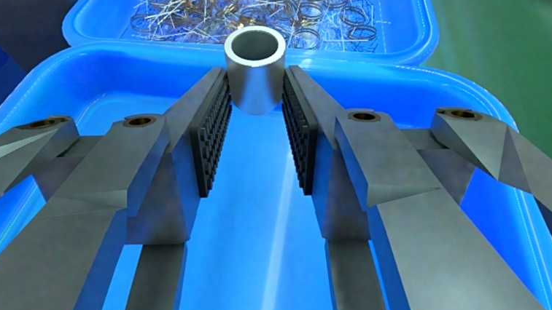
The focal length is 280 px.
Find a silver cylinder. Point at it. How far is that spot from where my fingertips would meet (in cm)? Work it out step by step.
Where the fingertips would meet: at (256, 89), depth ~ 13.0 cm
Silver cylinder: at (249, 89), depth ~ 11.5 cm
Forward = object depth - fingertip depth = 11.5 - 13.0 = -1.5 cm
Right of the fingertips ~ -0.3 cm
Down from the fingertips ~ 0.3 cm
Straight-line distance = sqrt(forward**2 + right**2 + down**2) = sqrt((-1.5)**2 + (-0.3)**2 + 0.3**2) = 1.6 cm
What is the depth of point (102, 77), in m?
0.210
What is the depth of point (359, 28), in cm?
25.9
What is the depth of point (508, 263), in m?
0.122
